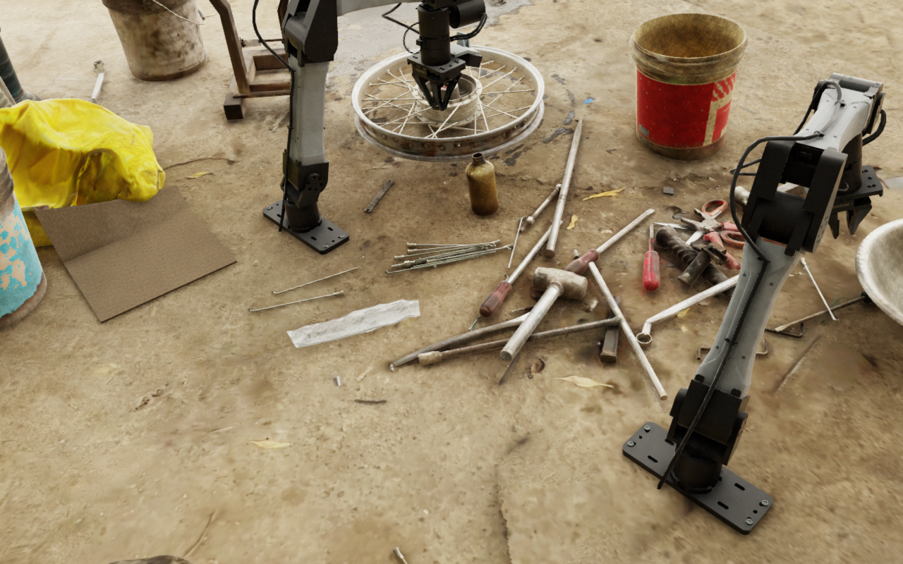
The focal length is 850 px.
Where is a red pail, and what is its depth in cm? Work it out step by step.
Position in the image: (693, 85)
Edge pixels: (661, 155), (695, 13)
Span in pixels = √((695 - 661)² + (155 - 13)²) = 146 px
Real span ≈ 29.9 cm
Depth = focal length × real span / span in pixels = 850 × 29.9 / 146 = 174.1 cm
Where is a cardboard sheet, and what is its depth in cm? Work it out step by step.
Position in the image: (116, 244)
Edge pixels: (66, 268), (191, 211)
Span in pixels = √((191 - 66)² + (268 - 211)²) = 137 px
Real span ≈ 25.8 cm
Depth = focal length × real span / span in pixels = 850 × 25.8 / 137 = 160.1 cm
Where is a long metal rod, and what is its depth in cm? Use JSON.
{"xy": [576, 137], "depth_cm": 179.6}
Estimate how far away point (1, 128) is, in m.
1.583
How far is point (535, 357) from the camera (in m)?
1.356
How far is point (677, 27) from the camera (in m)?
1.758
